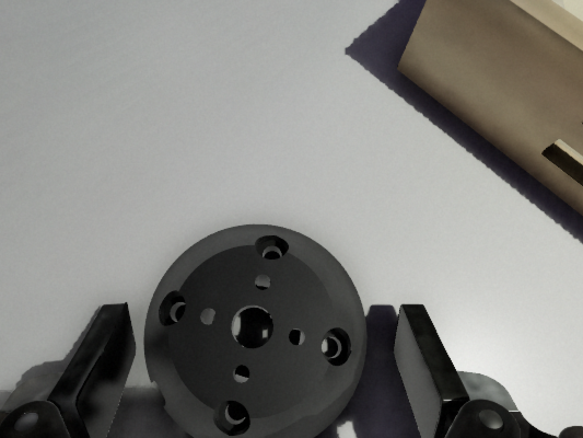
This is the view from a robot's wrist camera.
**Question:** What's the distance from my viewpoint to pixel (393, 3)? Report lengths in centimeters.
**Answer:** About 18.4 cm

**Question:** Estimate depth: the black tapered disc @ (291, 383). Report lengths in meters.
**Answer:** About 0.113 m

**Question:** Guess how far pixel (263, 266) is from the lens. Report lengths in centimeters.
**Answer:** About 12.2 cm

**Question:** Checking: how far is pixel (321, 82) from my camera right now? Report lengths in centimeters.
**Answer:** About 17.0 cm

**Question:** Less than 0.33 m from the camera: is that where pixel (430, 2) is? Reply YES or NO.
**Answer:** YES

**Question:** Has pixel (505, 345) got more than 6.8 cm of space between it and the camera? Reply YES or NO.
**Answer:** YES

